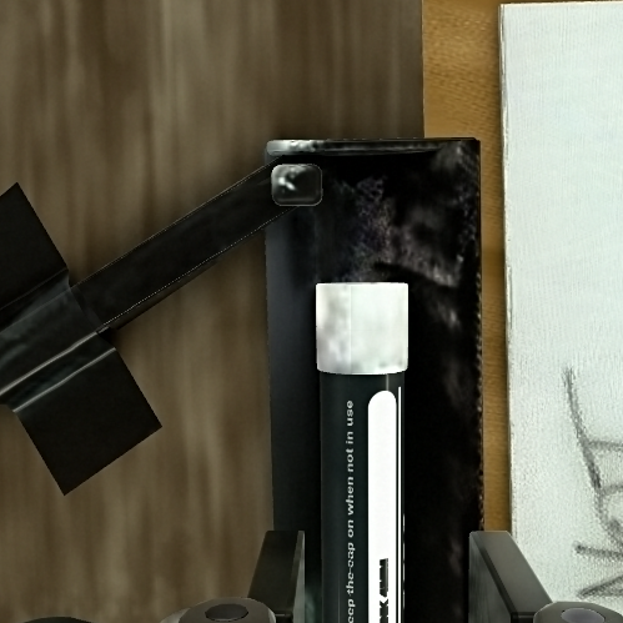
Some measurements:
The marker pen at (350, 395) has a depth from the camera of 15 centimetres.
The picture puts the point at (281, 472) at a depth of 17 centimetres.
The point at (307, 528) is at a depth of 17 centimetres.
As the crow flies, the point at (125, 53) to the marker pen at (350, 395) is 8 centimetres.
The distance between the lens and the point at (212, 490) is 18 centimetres.
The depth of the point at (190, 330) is 17 centimetres.
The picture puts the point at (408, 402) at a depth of 17 centimetres.
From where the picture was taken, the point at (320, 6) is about 17 centimetres away.
